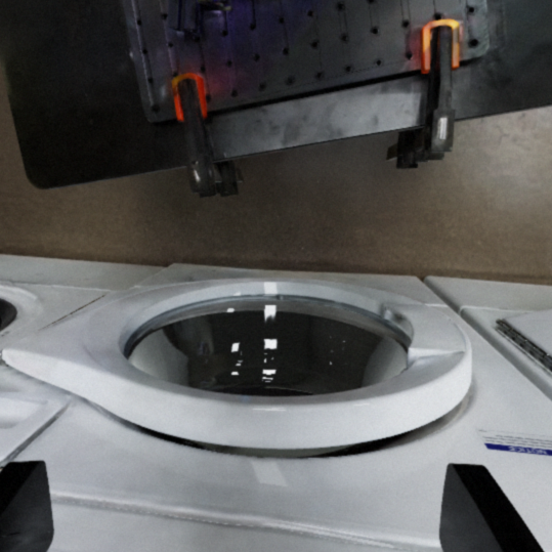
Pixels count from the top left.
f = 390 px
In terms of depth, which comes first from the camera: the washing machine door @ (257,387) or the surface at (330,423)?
The surface at (330,423)
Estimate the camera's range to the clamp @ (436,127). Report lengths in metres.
0.302m
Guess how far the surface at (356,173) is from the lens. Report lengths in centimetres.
106.8cm
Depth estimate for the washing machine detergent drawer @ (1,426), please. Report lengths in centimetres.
40.1cm
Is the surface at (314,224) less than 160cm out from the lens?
Yes
